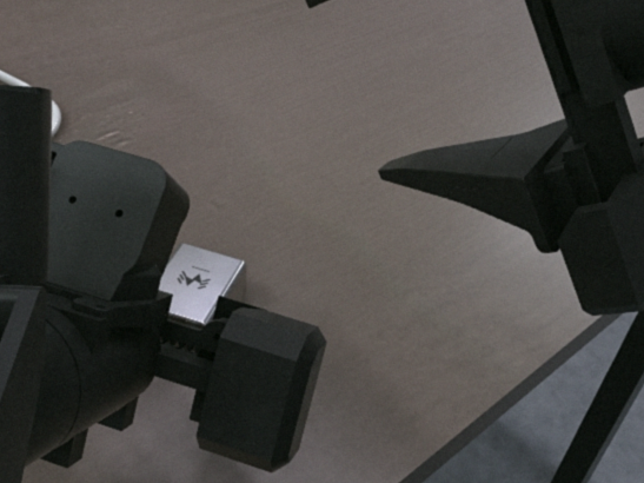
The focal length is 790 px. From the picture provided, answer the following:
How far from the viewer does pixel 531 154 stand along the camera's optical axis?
0.850 ft

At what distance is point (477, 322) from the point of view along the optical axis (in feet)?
1.53

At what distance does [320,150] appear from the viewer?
22.81 inches

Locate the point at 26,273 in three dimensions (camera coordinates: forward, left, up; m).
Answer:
(0.240, 0.088, -0.010)

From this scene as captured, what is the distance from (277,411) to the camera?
0.32 m

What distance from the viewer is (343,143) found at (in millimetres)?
588

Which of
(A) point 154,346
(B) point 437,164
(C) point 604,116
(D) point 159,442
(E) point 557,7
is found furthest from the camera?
(D) point 159,442

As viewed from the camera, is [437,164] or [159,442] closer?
[437,164]

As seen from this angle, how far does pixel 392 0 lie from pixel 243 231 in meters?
0.36

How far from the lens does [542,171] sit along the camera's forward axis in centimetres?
25.3

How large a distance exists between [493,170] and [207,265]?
22.7 centimetres

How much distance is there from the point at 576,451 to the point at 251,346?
0.94 m

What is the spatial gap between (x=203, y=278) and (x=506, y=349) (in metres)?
0.18

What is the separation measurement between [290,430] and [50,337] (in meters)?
0.10

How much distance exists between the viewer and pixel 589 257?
0.24 metres

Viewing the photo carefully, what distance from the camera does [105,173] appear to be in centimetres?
31.1

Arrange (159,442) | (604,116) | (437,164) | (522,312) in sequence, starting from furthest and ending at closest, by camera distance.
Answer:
(522,312) > (159,442) > (437,164) > (604,116)

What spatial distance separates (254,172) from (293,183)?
2.9 centimetres

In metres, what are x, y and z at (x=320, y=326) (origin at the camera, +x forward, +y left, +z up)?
(0.455, 0.001, -0.049)

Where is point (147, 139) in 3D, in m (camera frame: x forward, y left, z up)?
(0.573, 0.125, 0.073)

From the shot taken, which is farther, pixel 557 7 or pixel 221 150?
pixel 221 150

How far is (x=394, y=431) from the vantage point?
0.41 m
